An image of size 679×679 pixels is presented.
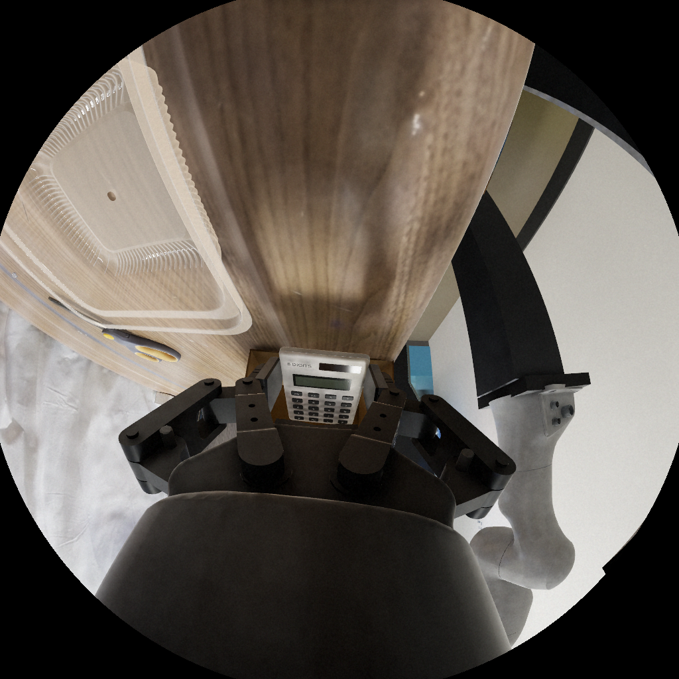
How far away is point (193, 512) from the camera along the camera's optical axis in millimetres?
22

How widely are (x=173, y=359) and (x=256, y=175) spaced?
303 millimetres

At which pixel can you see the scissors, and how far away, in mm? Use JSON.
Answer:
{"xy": [137, 343], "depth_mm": 229}

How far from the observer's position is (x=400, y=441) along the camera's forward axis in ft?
5.998

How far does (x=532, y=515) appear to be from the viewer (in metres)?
0.240

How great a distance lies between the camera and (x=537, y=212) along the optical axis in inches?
30.76

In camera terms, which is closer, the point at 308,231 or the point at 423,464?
the point at 308,231

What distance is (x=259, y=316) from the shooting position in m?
0.182

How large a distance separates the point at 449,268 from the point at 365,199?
56.16 inches

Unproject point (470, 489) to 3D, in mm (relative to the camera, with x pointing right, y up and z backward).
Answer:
(42, -48, -61)

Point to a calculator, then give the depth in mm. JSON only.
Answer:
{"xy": [326, 390], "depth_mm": 165}

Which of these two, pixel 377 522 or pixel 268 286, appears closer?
pixel 377 522

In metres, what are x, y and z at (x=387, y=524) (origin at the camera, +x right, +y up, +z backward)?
(0.006, -0.023, -0.024)

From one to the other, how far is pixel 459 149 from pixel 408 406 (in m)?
0.111

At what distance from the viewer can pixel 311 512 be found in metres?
0.024

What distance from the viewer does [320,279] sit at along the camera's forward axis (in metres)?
0.139

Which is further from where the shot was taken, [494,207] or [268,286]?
[494,207]

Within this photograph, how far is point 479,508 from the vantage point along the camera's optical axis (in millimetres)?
61

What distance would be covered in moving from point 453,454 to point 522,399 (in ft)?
1.225
